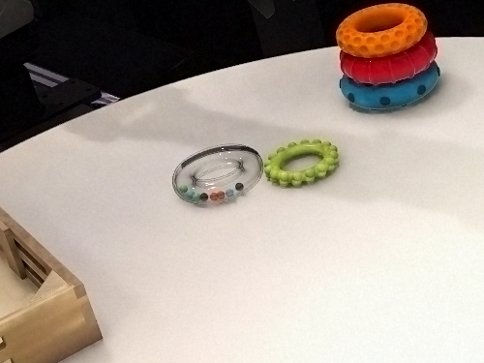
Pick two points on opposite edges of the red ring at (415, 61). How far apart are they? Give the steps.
Physical size ≈ 9.3 cm
Edges: (342, 72), (437, 50)
Apparent size = sqrt((437 - 342)^2 + (72 - 50)^2) = 98 px
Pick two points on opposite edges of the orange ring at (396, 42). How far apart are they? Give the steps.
Physical size ≈ 8.7 cm
Edges: (336, 41), (425, 19)
Apparent size = sqrt((425 - 336)^2 + (41 - 19)^2) = 92 px
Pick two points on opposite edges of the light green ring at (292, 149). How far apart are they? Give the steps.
Physical size ≈ 6.8 cm
Edges: (264, 170), (338, 153)
Apparent size = sqrt((338 - 264)^2 + (170 - 153)^2) = 76 px
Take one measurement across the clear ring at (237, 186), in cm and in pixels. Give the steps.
Physical size ≈ 8.2 cm
Edges: (174, 188), (262, 159)
Apparent size = sqrt((262 - 174)^2 + (188 - 159)^2) = 93 px
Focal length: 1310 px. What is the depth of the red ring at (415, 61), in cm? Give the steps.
Distance = focal length * physical size / apparent size = 1310 * 9.3 / 98 = 124.3 cm
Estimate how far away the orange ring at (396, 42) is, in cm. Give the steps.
Distance = focal length * physical size / apparent size = 1310 * 8.7 / 92 = 123.9 cm
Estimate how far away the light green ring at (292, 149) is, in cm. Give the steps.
Distance = focal length * physical size / apparent size = 1310 * 6.8 / 76 = 117.2 cm
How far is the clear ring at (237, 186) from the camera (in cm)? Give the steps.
Distance = focal length * physical size / apparent size = 1310 * 8.2 / 93 = 115.5 cm
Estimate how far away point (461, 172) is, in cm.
112.8
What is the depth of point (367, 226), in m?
1.08
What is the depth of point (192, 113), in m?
1.33
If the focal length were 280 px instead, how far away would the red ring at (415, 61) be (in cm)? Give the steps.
Distance = focal length * physical size / apparent size = 280 * 9.3 / 98 = 26.6 cm
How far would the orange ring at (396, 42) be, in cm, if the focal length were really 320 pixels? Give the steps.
Distance = focal length * physical size / apparent size = 320 * 8.7 / 92 = 30.3 cm
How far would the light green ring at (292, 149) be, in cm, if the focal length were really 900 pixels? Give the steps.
Distance = focal length * physical size / apparent size = 900 * 6.8 / 76 = 80.5 cm
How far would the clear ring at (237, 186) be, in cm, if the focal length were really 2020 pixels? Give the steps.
Distance = focal length * physical size / apparent size = 2020 * 8.2 / 93 = 178.1 cm
